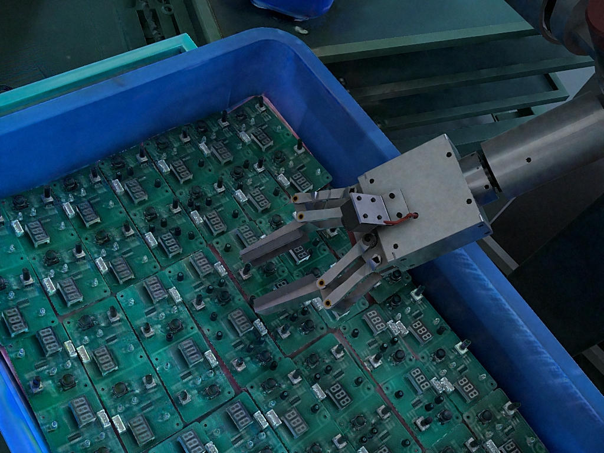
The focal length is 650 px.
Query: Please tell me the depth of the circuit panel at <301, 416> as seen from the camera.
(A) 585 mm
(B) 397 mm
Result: A
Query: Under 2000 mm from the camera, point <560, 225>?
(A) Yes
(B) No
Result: A
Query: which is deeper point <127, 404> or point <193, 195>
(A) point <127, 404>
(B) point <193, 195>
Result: B
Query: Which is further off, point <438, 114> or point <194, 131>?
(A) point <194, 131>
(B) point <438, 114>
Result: B
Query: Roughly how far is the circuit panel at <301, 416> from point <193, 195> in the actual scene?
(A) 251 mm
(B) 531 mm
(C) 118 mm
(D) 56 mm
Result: A
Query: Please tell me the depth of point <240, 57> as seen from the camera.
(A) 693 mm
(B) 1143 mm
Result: A
